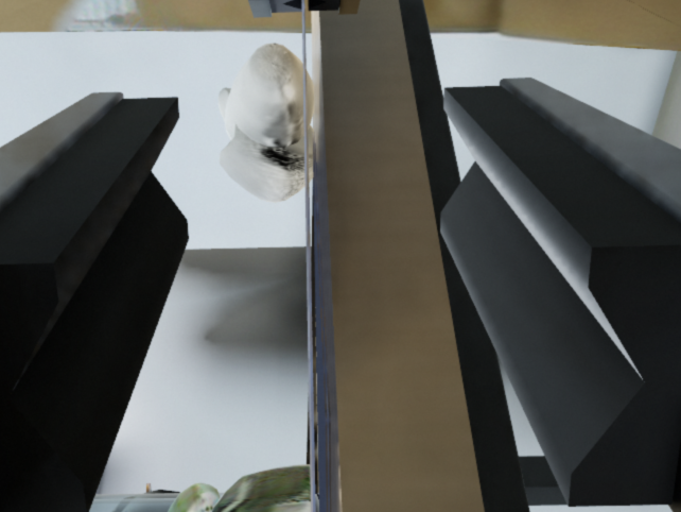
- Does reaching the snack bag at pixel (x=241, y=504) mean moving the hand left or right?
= left
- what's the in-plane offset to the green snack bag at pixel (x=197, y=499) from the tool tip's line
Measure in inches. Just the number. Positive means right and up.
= -2.4, -11.0
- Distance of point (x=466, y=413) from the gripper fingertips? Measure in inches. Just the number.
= 2.8
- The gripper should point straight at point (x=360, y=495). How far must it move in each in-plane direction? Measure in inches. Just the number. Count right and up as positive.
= +0.4, -2.5
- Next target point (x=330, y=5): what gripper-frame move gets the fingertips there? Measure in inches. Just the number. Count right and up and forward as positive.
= +0.2, +0.5, +4.2
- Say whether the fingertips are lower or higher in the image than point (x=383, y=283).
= higher
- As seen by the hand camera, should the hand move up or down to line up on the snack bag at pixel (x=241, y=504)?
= down
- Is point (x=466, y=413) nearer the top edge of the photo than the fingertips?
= no
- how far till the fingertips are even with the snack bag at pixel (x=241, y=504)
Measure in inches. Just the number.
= 13.1
